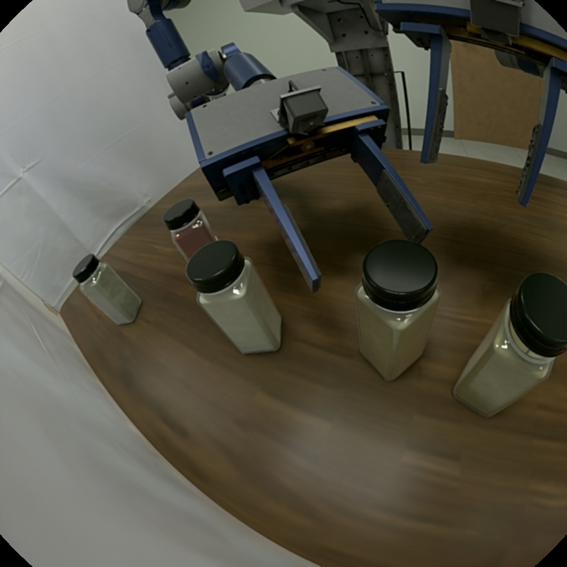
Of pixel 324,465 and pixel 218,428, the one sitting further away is pixel 218,428.
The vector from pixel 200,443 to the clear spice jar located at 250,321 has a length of twelve centimetres.
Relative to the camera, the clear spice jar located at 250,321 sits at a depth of nineteen centimetres.
